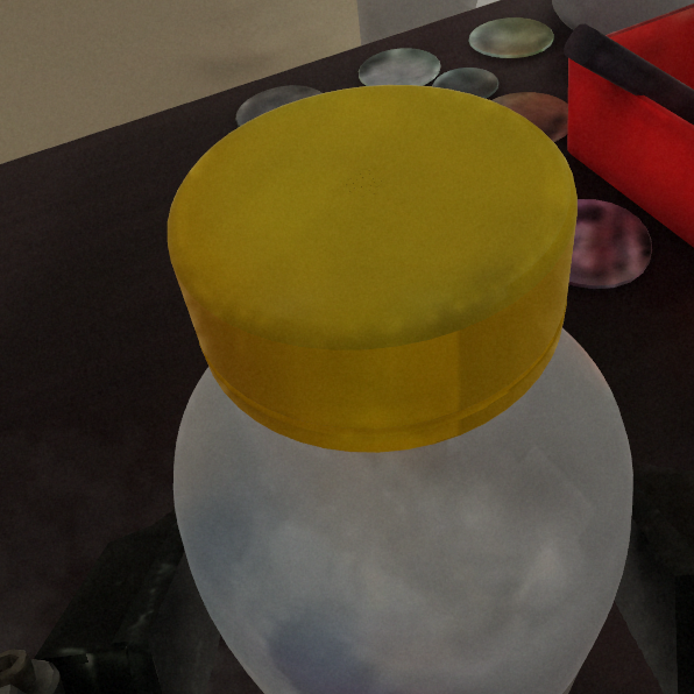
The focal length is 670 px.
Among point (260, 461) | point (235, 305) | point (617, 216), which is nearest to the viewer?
point (235, 305)

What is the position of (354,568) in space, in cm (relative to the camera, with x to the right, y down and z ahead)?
(0.1, 2.4, 7.4)

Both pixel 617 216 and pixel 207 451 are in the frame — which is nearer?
pixel 207 451

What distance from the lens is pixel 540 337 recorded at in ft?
0.199

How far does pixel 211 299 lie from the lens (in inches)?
2.21

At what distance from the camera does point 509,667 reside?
0.077 metres

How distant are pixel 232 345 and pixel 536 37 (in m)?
0.461

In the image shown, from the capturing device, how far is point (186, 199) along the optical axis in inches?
2.56

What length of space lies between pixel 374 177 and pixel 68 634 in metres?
0.066

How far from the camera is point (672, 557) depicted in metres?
0.080

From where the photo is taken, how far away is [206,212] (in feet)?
0.208

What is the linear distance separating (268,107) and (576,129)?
192 mm

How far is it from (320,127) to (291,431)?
0.032 metres

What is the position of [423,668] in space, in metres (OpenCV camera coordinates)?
(0.008, 0.036, 0.074)

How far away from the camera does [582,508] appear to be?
78 mm

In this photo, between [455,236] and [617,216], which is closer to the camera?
[455,236]

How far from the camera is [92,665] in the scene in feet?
0.257
